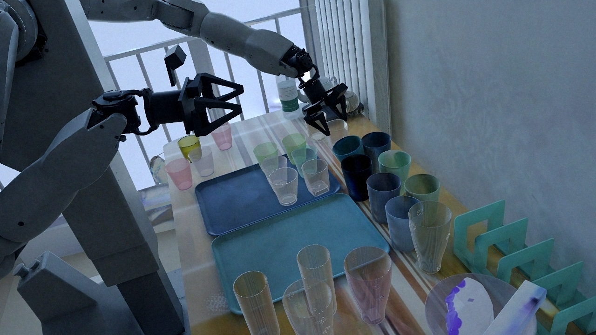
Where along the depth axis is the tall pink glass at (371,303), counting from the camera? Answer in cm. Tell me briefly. Roughly 80 centimeters.
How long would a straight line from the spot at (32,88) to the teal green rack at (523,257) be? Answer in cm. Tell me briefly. ~105 centimeters
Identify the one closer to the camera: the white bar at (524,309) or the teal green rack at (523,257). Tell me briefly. Pretty sure it's the white bar.
